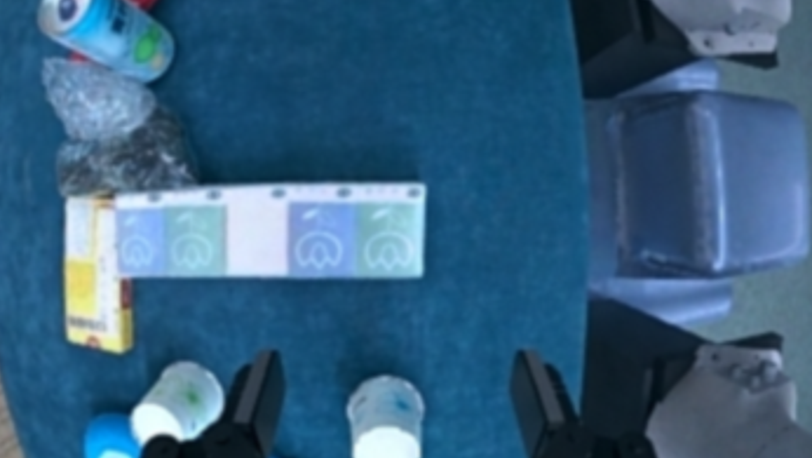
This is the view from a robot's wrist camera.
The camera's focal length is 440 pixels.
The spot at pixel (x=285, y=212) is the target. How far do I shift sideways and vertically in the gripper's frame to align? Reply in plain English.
In the gripper frame, pointing the fingers straight at the spot at pixel (x=285, y=212) calls for a shift of 85 millimetres to the left and 17 millimetres down.
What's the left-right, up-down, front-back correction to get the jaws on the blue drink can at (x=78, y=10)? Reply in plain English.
Approximately 223 millimetres to the left, 160 millimetres up and 153 millimetres forward.
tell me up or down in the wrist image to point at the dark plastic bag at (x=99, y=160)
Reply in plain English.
That's a move up.
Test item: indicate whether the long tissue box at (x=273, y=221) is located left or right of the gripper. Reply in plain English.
For the long tissue box at (x=273, y=221), it's left.
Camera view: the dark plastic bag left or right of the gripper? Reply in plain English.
Should be left.
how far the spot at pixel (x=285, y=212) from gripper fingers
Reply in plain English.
Close to 208 millimetres.
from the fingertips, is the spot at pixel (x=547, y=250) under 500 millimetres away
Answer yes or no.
Yes
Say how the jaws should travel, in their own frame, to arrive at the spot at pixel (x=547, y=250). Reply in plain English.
Using the gripper's own axes, the move from the fingertips to the spot at pixel (x=547, y=250) is 142 millimetres to the right, 67 millimetres down and 225 millimetres forward.
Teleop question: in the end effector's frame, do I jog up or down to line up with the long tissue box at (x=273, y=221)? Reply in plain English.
In the tool frame, pointing straight at the long tissue box at (x=273, y=221) requires the gripper to move down.
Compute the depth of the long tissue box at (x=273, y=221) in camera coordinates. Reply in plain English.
Somewhere near 337 millimetres.
